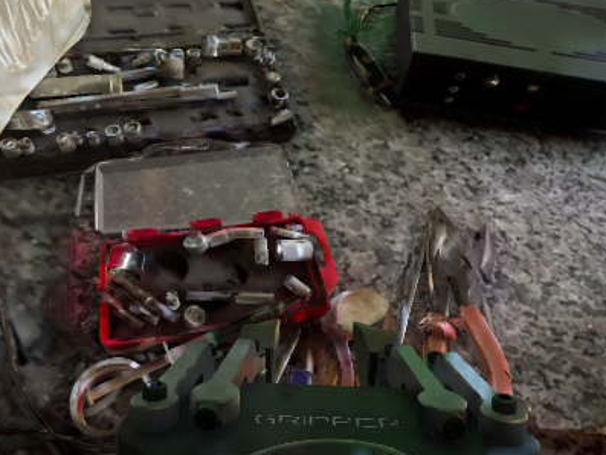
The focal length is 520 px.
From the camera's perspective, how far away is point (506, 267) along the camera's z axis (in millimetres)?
438

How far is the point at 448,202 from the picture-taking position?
47.0 centimetres

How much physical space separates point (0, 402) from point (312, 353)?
0.204 m

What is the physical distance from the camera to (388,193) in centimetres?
46.9

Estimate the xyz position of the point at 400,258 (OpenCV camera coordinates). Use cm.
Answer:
(8.1, 2.6, 43.2)

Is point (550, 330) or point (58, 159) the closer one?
point (550, 330)

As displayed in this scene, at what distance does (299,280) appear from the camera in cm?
39.7

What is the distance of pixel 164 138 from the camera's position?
462 millimetres

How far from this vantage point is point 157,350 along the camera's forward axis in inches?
14.52

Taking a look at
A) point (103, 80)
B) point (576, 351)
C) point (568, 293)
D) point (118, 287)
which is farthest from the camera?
point (103, 80)

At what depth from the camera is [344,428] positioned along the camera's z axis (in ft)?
0.389

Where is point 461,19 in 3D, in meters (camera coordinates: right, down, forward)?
(0.160, -0.209, 0.520)

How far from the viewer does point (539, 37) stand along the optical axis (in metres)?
0.518

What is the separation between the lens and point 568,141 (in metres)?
0.532

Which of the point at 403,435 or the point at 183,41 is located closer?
the point at 403,435

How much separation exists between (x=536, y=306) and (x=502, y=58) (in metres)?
0.234

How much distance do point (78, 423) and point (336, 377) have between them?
167 mm

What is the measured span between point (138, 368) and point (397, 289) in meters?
0.200

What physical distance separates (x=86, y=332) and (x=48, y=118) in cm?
18.4

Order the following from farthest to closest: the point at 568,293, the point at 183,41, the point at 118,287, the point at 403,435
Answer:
the point at 183,41 > the point at 568,293 > the point at 118,287 > the point at 403,435

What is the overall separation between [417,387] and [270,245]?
28.8 centimetres

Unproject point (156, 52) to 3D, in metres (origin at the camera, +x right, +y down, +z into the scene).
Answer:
(-0.138, -0.165, 0.495)

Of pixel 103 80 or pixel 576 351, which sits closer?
pixel 576 351
